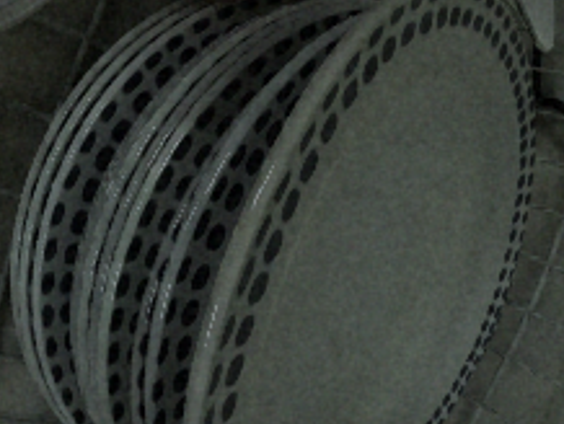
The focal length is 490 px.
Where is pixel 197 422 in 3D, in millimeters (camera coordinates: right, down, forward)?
(-18, 49, 106)

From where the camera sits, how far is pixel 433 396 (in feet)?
0.90

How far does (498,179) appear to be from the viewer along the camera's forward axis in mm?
258

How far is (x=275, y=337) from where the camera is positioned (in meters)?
0.14

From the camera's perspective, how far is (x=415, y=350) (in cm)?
24.7

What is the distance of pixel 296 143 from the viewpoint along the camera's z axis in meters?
0.10

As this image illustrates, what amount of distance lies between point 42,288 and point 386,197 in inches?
4.97

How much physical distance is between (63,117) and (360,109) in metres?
0.10

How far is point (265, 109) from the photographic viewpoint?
0.446 ft

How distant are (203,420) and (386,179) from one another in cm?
10.5

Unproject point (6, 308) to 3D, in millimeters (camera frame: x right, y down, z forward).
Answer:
(-116, 41, 183)

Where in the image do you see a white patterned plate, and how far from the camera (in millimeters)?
(384, 347), 214 millimeters

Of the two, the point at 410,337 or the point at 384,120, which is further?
the point at 410,337

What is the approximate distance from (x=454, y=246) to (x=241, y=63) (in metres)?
0.15

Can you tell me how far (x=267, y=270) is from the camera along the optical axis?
0.12 m

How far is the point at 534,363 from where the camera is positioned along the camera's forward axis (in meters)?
0.36

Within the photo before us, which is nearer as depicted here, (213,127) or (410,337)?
(213,127)
